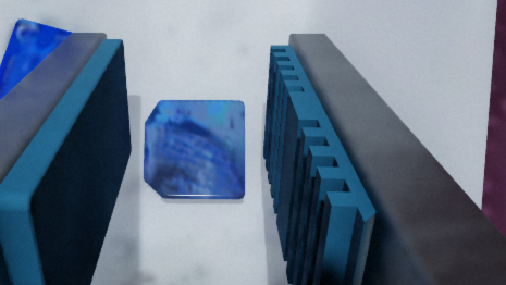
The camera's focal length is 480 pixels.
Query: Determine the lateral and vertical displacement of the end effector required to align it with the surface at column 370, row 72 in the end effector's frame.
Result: Go 3.1 cm to the right and 0.3 cm up.
